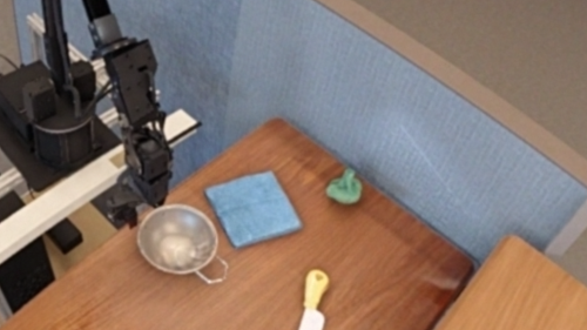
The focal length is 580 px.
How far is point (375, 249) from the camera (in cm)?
80.2
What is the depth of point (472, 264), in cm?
83.3
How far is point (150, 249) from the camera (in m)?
0.675
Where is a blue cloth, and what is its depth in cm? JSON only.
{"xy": [257, 199], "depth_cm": 79.0}
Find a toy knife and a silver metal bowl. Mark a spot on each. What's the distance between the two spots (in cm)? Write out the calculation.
Toy knife: pixel (318, 287), depth ≈ 72.5 cm
Silver metal bowl: pixel (193, 246), depth ≈ 70.3 cm
Gap in the image plane ≈ 16.4 cm
Depth gap = 72.5 - 70.3 = 2.2 cm
Distance = √(gap in the image plane² + depth gap²) = √(16.4² + 2.2²) = 16.5 cm
